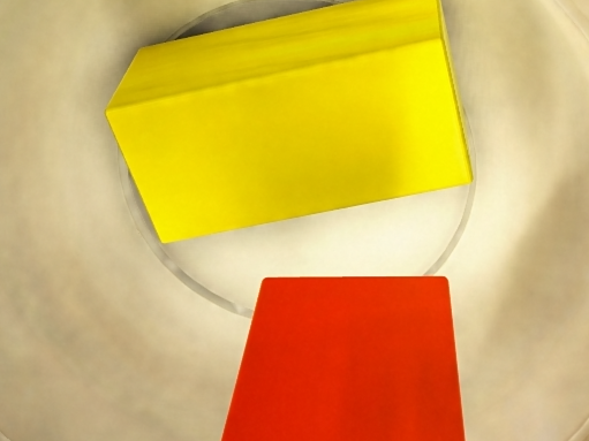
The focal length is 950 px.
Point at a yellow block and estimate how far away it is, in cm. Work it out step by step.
Position in the image: (349, 104)
Edge pixels: (121, 151), (457, 82)
Apparent size = sqrt((457 - 121)^2 + (151 - 82)^2) = 343 px
Actual size: about 6.1 cm
Depth = focal length * actual size / apparent size = 950 * 6.1 / 343 = 16.9 cm
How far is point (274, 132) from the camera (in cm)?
16.7
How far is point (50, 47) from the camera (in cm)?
18.6
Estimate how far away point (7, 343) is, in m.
0.192
